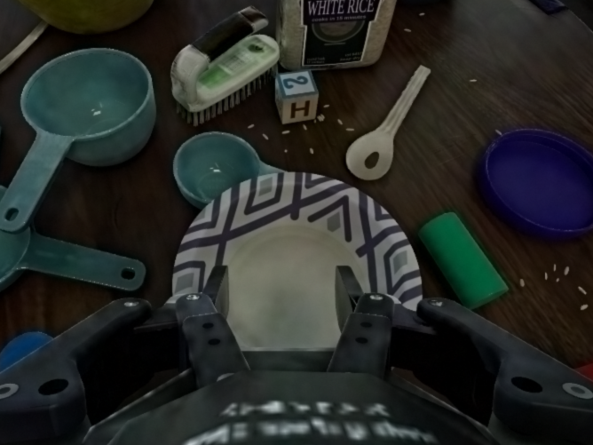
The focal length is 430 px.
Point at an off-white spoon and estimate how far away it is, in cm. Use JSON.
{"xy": [397, 113], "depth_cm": 37.3}
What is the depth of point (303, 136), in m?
0.362
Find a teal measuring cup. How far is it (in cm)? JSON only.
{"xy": [81, 97], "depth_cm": 35.3}
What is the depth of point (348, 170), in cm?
34.4
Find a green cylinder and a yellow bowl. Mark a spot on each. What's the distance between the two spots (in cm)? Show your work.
Green cylinder: at (459, 269), depth: about 27.4 cm
Yellow bowl: at (107, 8), depth: about 38.6 cm
Gap in the image plane: about 34.9 cm
Depth gap = 38.6 - 27.4 = 11.2 cm
Distance = sqrt(gap in the image plane^2 + depth gap^2) = sqrt(34.9^2 + 11.2^2) = 36.7 cm
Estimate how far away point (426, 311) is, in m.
0.133
